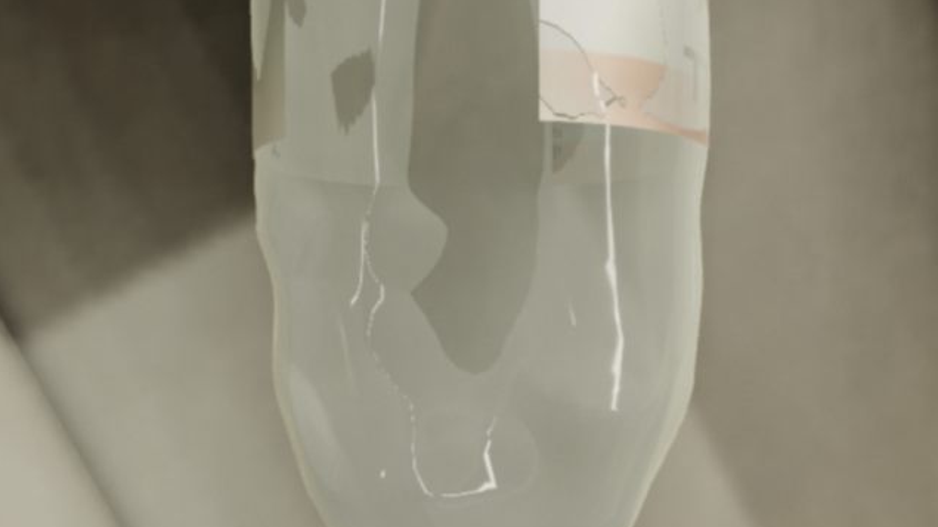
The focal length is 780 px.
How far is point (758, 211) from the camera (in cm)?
18.7
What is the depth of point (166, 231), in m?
0.188
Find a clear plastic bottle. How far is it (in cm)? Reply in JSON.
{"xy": [494, 173], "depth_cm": 10.8}
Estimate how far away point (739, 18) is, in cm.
18.4
